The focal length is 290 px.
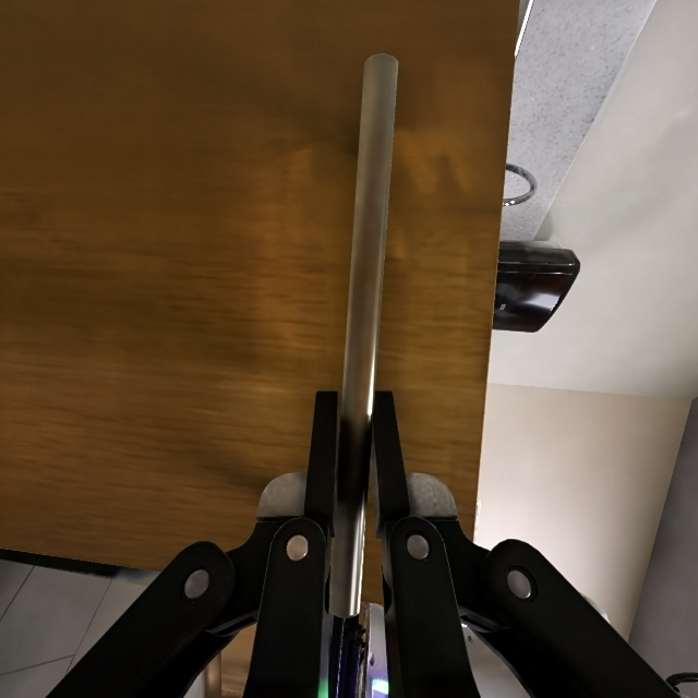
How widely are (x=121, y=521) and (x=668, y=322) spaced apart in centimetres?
193.1

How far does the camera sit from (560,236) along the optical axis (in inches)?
41.39

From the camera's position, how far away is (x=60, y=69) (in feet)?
0.424

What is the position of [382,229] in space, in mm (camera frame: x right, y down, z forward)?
(10, -35, 85)

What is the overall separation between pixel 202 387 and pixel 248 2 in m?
0.163

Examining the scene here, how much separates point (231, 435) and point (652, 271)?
63.19 inches

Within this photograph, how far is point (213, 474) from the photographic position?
128 millimetres

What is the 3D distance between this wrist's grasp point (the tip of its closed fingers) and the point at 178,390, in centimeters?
8.2

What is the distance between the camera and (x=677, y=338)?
1.362 metres

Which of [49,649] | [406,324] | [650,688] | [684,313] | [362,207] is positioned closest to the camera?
[650,688]

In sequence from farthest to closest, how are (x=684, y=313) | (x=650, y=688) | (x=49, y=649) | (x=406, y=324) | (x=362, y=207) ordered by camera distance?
(x=684, y=313)
(x=49, y=649)
(x=406, y=324)
(x=362, y=207)
(x=650, y=688)

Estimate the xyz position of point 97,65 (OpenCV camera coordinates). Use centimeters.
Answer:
(-11.1, -12.4, 12.7)

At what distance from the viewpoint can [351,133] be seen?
0.388ft

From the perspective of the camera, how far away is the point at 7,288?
0.443ft

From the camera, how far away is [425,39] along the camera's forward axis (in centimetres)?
11.5

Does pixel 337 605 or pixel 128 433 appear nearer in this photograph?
pixel 337 605

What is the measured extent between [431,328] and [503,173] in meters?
0.066

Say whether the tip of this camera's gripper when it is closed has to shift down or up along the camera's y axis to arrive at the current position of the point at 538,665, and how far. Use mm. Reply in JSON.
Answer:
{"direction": "down", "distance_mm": 47}

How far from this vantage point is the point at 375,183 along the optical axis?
84 millimetres

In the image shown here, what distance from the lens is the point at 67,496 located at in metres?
0.135

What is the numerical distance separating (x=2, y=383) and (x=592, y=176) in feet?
4.301

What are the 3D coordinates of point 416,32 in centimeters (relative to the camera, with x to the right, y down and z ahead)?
(2.7, -12.6, 11.5)

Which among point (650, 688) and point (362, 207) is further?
point (362, 207)

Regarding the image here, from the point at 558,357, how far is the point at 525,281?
824mm

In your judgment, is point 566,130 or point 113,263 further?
point 566,130

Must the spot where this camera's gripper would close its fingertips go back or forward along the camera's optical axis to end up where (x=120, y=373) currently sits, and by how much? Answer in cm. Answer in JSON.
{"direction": "forward", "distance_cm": 2.9}

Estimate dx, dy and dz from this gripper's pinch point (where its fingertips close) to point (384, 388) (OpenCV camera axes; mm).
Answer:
(13, -5, 18)
